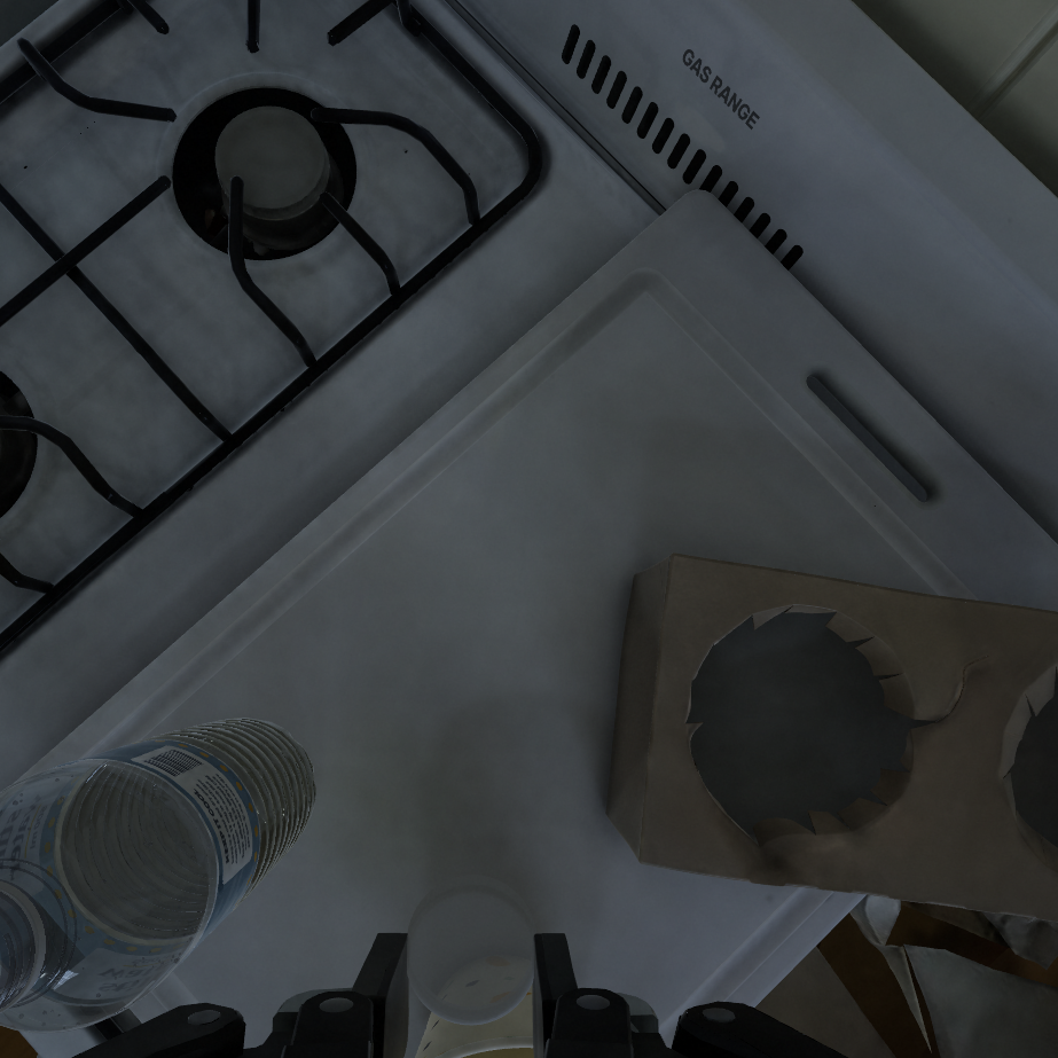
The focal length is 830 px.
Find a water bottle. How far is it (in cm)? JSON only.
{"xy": [69, 916], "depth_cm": 18.3}
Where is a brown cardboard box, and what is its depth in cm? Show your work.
Position in the image: (992, 743)
Endpoints: (911, 901), (955, 597)
Size in pixels = sqrt((955 - 911)**2 + (901 - 597)**2) = 307 px
Actual size ~ 10.8 cm
Depth = focal length * actual size / size in pixels = 830 * 10.8 / 307 = 29.2 cm
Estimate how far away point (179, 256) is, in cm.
45.7
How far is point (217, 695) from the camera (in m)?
0.366
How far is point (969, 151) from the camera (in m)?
0.337
